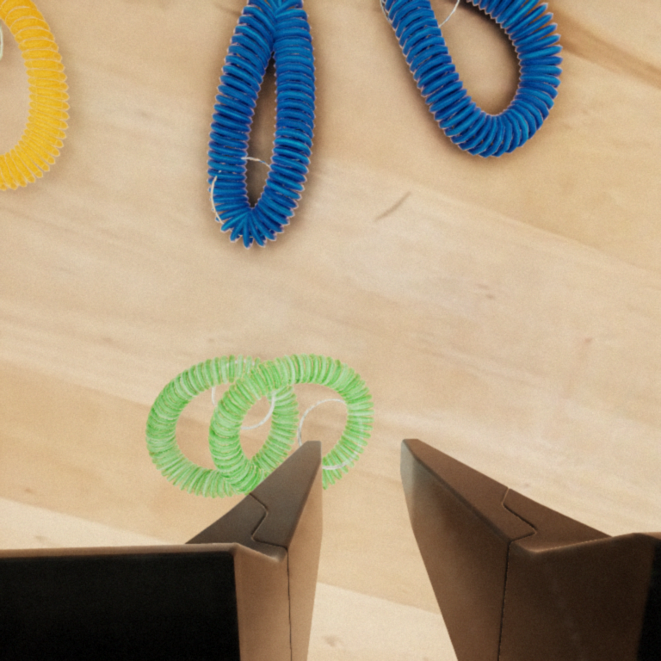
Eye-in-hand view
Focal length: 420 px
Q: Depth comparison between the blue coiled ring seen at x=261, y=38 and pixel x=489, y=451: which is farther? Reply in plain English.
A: Pixel x=489, y=451 is deeper.
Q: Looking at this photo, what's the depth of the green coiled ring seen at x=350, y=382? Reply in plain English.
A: The green coiled ring seen at x=350, y=382 sits about 124 millimetres away.
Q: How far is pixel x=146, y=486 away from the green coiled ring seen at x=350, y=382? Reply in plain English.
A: 80 millimetres
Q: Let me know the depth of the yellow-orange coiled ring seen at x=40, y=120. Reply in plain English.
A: Its depth is about 108 millimetres.
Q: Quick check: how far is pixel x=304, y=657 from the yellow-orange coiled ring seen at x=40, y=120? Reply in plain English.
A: It comes to 136 millimetres.
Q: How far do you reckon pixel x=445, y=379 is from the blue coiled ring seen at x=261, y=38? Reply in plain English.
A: approx 110 millimetres
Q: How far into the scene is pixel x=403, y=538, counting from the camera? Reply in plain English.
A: The camera is 149 millimetres from pixel x=403, y=538.
